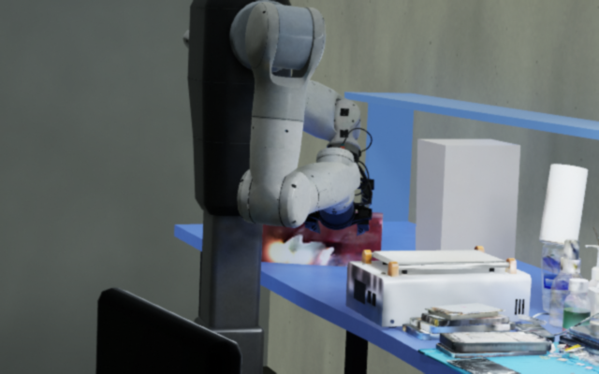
> Given 200 centimetres, is the paper towel roll at (560, 205) nearer the camera than that? Yes or no?
no
> the camera and the surface at (195, 149) more than 200 centimetres apart? Yes or no?
yes
> How far from the camera would you say the surface at (274, 219) is? No need to be exact. Say it as you would aloud.
two hundred fifty-one centimetres
> The surface at (479, 189) — depth? No need to be exact. Say it as you would aloud.
two hundred ninety-five centimetres
> Quick one: depth of the surface at (218, 243)? No need to be exact. Say it as you would aloud.
two hundred sixty-nine centimetres
